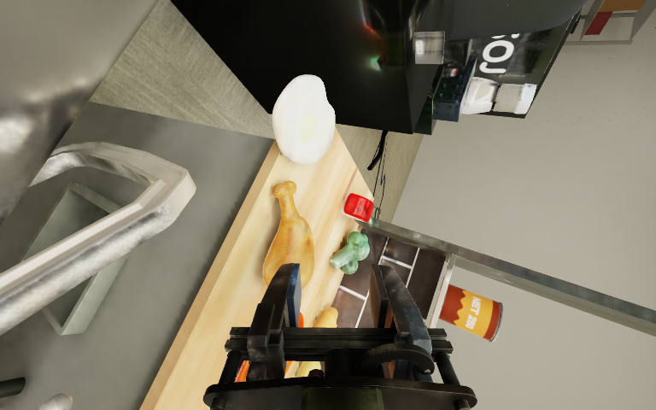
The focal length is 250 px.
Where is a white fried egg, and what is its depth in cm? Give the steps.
Position in the image: (295, 122)
Opposite edges: (303, 75), (303, 164)
Apparent span = 164 - 75 = 89 px
Physical span: about 6.3 cm
Depth = focal length * physical span / apparent span = 250 * 6.3 / 89 = 17.7 cm
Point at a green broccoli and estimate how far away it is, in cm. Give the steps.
Position in the image: (349, 257)
Opposite edges: (340, 269), (365, 234)
Apparent span = sqrt((365 - 340)^2 + (269 - 234)^2) = 43 px
Physical span: about 5.7 cm
Depth = focal length * physical span / apparent span = 250 * 5.7 / 43 = 33.1 cm
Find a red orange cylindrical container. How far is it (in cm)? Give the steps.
Position in the image: (463, 305)
Opposite edges: (465, 330), (478, 294)
Apparent span = sqrt((478 - 465)^2 + (330 - 294)^2) = 38 px
Physical span: about 4.2 cm
Depth = focal length * physical span / apparent span = 250 * 4.2 / 38 = 27.6 cm
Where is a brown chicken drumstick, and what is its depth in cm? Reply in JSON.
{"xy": [296, 246], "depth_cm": 18.1}
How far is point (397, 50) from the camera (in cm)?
44.7
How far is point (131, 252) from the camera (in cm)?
22.8
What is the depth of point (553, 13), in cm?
86.6
